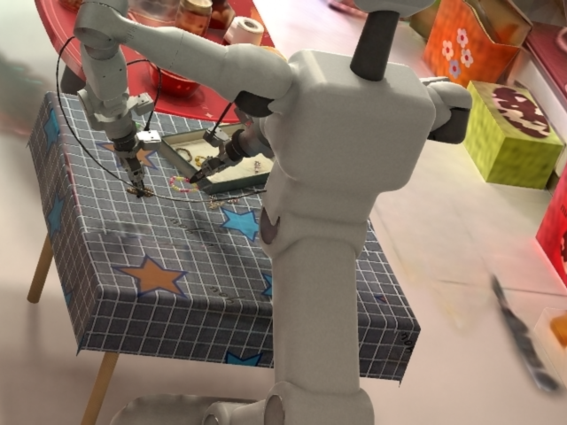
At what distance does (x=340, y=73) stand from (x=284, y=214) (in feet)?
1.068

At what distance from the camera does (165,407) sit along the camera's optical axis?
14.587 feet

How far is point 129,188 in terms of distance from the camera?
4.475 meters

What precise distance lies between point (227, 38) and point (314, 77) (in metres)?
1.707

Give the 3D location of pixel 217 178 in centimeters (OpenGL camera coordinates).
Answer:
(-15.9, 8.2, -478.8)

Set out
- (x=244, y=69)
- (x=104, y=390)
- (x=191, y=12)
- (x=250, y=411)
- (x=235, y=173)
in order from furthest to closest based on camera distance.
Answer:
1. (x=191, y=12)
2. (x=235, y=173)
3. (x=104, y=390)
4. (x=250, y=411)
5. (x=244, y=69)

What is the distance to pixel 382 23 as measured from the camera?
3.986 meters

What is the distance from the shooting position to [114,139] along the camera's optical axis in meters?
4.330

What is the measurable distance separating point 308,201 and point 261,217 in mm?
151

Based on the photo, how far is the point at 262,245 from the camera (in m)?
4.203

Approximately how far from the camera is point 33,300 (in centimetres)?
508.3

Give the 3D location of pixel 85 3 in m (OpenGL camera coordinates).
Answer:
(-0.390, 0.413, -3.916)

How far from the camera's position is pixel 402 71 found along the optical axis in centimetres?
411.2

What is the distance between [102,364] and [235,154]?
1.836ft

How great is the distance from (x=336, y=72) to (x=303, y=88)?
84mm

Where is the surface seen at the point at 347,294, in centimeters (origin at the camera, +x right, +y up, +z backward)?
(13.4, -17.0, -413.5)

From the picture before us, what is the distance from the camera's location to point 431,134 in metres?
4.134

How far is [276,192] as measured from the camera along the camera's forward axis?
4.146 metres

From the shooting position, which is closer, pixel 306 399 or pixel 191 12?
pixel 306 399

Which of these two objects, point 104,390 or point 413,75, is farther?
point 104,390

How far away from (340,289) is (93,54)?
70.4 cm

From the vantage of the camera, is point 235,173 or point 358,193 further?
point 235,173

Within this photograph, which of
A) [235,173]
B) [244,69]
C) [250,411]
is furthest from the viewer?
[235,173]
